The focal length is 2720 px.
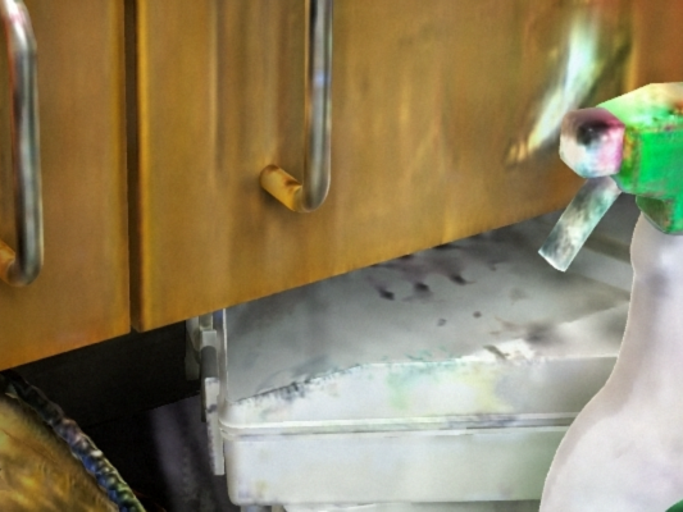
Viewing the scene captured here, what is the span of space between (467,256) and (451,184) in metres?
0.125

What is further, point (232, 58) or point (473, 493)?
point (473, 493)

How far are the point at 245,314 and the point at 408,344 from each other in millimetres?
81

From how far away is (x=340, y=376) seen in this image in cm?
104.9

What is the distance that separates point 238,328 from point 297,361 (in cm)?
4.5

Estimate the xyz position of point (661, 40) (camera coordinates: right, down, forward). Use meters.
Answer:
(0.121, -0.081, 1.026)

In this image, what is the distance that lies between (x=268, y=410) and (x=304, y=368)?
2.2 cm

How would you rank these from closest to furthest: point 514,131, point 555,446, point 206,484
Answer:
point 514,131
point 555,446
point 206,484

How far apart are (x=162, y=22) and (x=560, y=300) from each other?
26.0 cm

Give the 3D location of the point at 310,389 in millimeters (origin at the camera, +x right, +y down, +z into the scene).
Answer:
(-12, 52, 1051)

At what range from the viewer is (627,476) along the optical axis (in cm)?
98.5

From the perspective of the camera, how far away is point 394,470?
42.21 inches

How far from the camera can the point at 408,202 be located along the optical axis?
3.256 ft

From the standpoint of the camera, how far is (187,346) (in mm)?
1269

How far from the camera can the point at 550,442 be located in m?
1.070

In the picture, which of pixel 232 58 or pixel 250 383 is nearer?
pixel 232 58

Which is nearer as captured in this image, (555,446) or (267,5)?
(267,5)

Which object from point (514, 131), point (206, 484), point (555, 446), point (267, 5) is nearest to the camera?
point (267, 5)

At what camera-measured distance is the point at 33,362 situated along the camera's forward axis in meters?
1.315

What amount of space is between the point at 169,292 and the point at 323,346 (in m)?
0.131

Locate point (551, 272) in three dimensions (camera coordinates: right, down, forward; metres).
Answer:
(0.086, 0.007, 1.111)

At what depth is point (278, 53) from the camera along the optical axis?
36.61 inches

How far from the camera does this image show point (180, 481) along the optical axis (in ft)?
3.969
